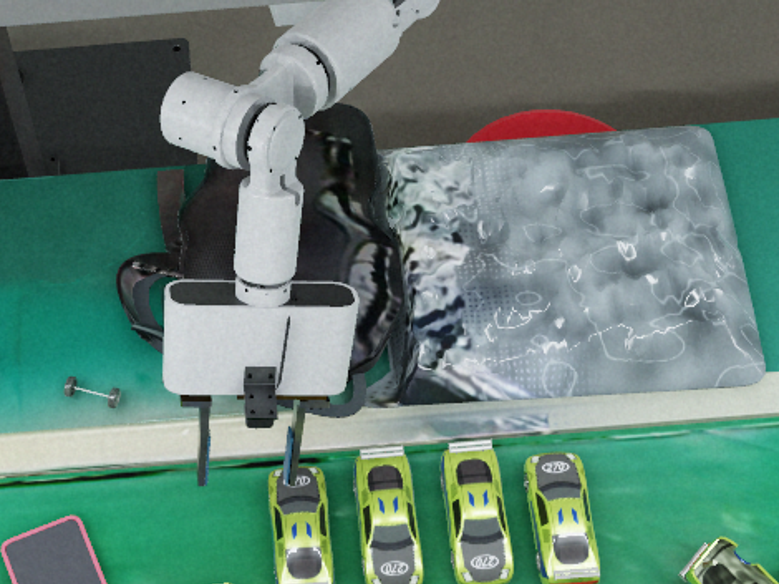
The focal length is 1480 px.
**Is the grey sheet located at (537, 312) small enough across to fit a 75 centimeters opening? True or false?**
true

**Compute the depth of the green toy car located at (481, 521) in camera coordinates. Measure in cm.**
around 137 centimeters

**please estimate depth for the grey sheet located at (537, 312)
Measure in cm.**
around 144 centimeters

